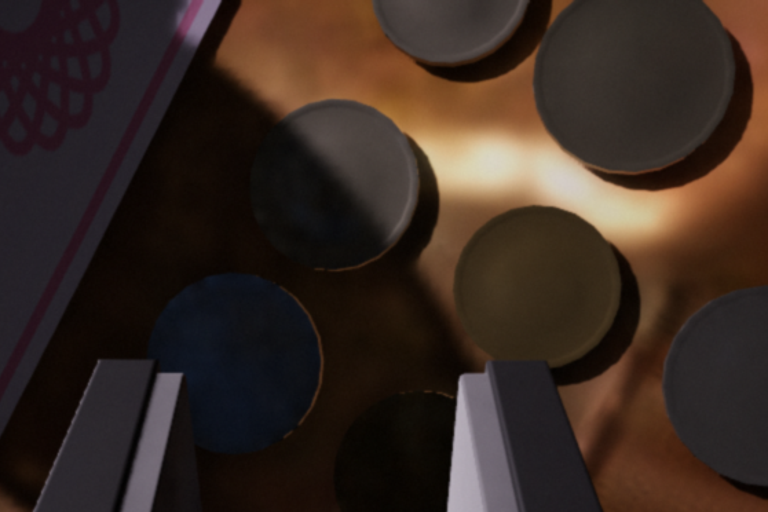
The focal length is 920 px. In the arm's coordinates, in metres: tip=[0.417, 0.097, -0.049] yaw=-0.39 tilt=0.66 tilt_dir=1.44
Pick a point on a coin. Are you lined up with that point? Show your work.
Coin: pixel (333, 198)
Where the gripper would land if it went straight down: (360, 442)
Gap right in the image ≈ -0.004 m
Gap up in the image ≈ 0.035 m
Image right, in the arm's axes = (cos(yaw), sin(yaw)) = (cos(-0.39), sin(-0.39)) = (0.925, -0.380)
Image up, in the arm's axes = (-sin(yaw), cos(yaw)) = (0.380, 0.925)
Move = gap right × image right + gap up × image up = -0.004 × (0.925, -0.380) + 0.035 × (0.380, 0.925) = (0.010, 0.034) m
Goal = tip + move = (0.417, 0.097) + (0.010, 0.034) = (0.427, 0.131) m
Length of the move = √(0.010² + 0.034²) = 0.035 m
Lined up (within 0.02 m)? 0.035 ≥ 0.02, so no
